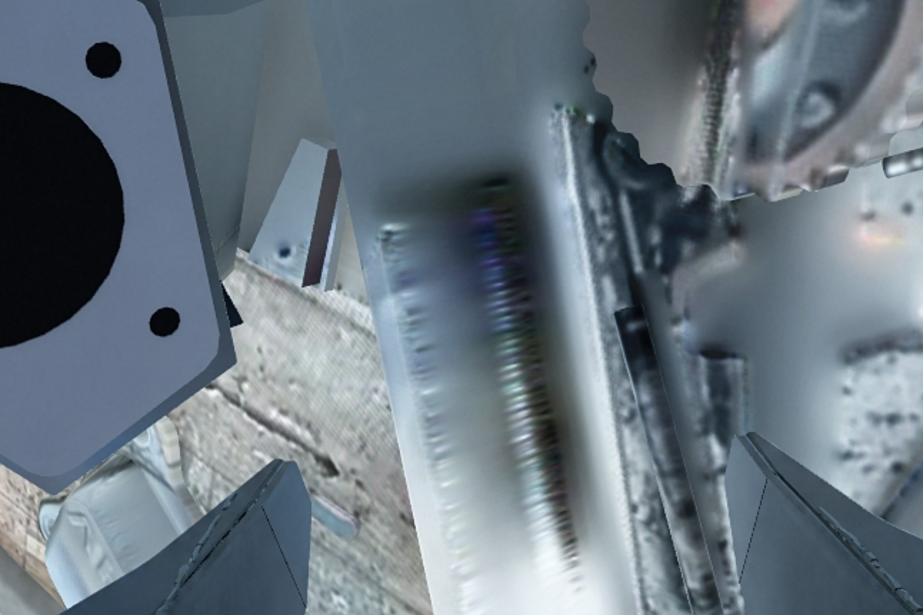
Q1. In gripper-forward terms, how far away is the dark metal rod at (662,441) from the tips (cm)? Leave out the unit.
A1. 8.1

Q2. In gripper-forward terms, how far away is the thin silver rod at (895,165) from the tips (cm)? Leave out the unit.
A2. 9.9

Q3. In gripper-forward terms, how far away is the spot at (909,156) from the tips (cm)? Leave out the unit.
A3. 9.9

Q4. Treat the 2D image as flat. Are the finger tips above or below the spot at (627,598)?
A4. above

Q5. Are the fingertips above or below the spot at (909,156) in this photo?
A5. below

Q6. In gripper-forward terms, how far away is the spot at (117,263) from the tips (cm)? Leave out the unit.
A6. 8.7

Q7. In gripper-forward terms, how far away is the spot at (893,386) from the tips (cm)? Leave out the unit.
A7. 7.2

